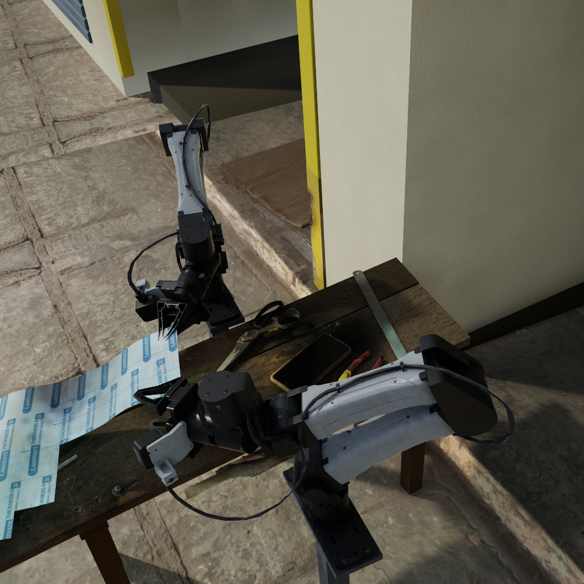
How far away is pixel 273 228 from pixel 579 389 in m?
1.242

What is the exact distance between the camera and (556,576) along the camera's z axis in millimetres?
1493

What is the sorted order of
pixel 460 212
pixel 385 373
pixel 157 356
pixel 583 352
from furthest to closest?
pixel 583 352, pixel 460 212, pixel 157 356, pixel 385 373

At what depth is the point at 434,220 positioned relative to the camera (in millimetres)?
1677

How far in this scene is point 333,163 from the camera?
1.857 metres

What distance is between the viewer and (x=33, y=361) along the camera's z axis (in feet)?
7.420

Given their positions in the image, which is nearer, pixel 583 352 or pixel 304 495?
pixel 304 495

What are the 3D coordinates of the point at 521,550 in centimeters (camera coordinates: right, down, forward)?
(52.1, 58.6, 157.4)

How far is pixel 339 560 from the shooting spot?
1051 mm

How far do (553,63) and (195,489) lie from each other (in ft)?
4.431

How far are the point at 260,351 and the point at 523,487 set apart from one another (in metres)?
0.683

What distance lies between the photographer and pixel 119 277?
260.4cm

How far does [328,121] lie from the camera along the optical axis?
1.801 metres

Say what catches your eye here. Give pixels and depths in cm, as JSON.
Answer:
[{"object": "silver metal ruler", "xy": [394, 338], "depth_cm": 144.1}, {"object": "black phone", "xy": [329, 352], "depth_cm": 140.5}, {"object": "large metal scissors", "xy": [250, 339], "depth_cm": 144.4}]

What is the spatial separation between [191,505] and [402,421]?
960 mm

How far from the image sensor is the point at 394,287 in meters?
1.569

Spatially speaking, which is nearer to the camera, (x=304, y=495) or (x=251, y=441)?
(x=251, y=441)

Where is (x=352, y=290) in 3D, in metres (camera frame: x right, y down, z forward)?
(0.136, -0.003, 1.570)
